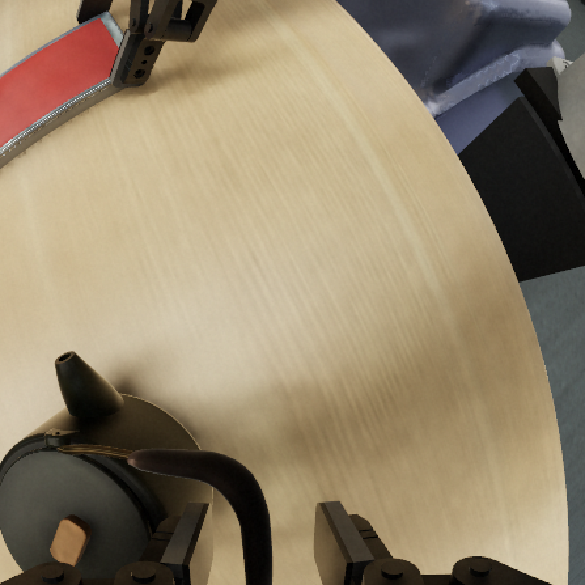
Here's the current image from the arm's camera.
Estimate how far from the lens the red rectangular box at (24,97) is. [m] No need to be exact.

It's roughly 0.16 m from the lens.

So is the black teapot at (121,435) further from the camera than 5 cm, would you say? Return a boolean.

true

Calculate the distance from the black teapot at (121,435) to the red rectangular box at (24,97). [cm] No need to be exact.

It comes to 21 cm.

